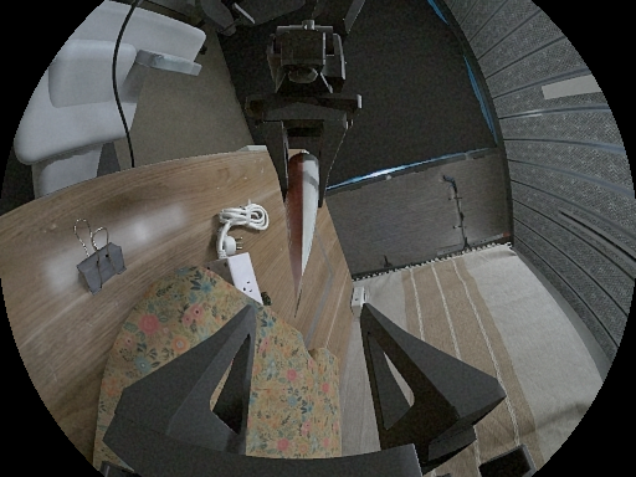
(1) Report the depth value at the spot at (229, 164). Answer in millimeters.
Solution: 389 mm.
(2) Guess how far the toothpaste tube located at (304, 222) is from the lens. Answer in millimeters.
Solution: 150 mm.
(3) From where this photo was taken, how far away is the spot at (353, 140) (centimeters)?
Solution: 182.8 cm.
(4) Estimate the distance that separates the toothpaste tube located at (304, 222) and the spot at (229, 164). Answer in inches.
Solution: 12.6 in.
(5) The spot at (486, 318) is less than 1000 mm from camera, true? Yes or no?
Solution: Yes.
